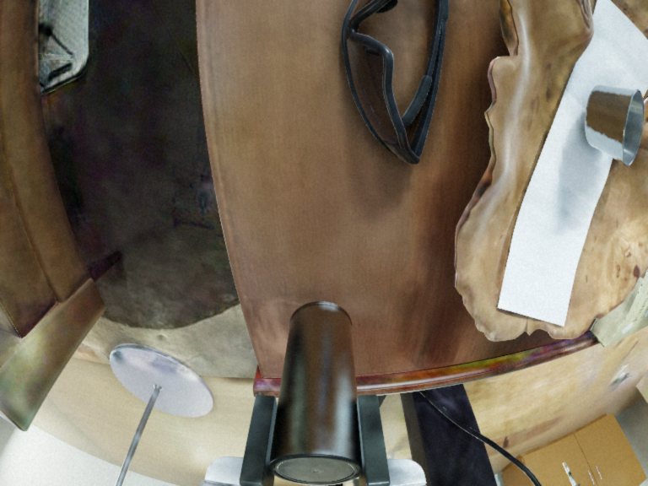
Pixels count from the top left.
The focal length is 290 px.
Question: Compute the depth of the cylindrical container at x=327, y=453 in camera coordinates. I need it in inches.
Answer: 2.8

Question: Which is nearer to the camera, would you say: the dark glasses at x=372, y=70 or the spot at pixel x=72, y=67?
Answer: dark glasses at x=372, y=70

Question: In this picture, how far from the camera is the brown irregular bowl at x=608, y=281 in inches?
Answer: 6.2

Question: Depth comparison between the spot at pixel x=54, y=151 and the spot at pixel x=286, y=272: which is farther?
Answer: spot at pixel x=54, y=151

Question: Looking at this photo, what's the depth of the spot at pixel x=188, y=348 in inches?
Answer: 32.2

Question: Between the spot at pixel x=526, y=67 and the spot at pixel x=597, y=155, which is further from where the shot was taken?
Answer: spot at pixel x=597, y=155

